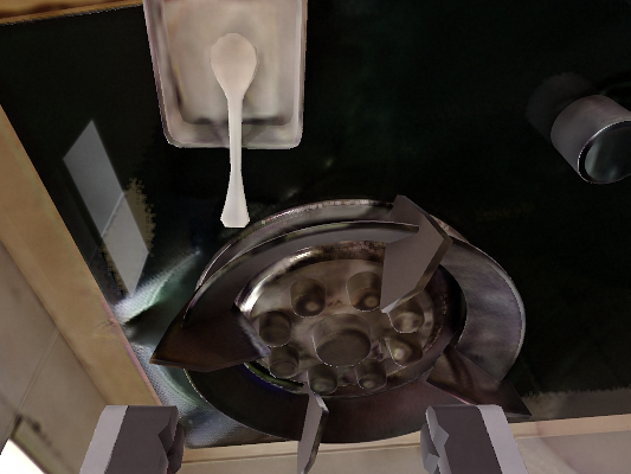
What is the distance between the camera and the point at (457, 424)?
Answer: Approximately 0.096 m.
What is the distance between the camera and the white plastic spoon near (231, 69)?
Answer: Approximately 0.217 m.
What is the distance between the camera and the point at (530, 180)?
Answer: Approximately 0.303 m.
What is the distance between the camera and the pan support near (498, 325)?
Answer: Approximately 0.331 m.
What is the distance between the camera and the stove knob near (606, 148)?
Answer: Approximately 0.251 m.
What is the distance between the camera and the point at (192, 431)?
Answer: Approximately 0.473 m.
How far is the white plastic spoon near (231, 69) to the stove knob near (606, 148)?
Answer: Approximately 0.197 m.
